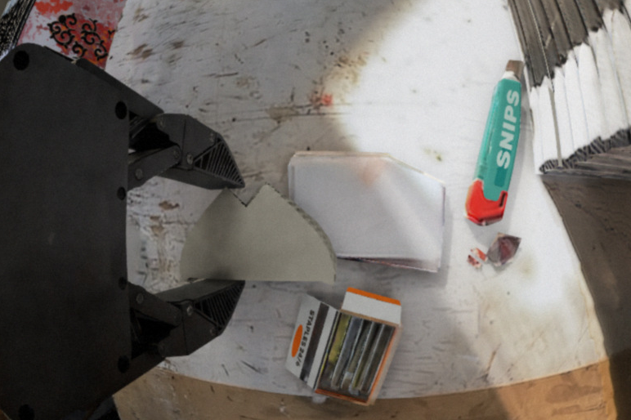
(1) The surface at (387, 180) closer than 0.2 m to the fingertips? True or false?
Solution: True.
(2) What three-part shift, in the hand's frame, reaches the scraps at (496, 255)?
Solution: It's 0.190 m right, 0.017 m down and 0.027 m forward.
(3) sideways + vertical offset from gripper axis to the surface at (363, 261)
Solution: Move the gripper 0.089 m right and 0.019 m down.
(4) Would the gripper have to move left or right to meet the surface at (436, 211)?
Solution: From what I can see, right.
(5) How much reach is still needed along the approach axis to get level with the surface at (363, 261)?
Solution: Roughly 0.020 m.
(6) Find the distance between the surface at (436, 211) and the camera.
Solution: Estimated at 0.199 m.
